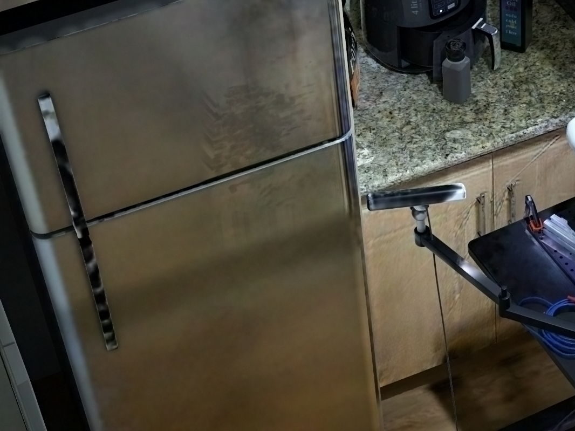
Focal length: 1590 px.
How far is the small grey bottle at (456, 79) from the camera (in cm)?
414.5
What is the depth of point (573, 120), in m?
3.604
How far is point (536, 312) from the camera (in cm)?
308.7
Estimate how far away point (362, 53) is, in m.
4.352
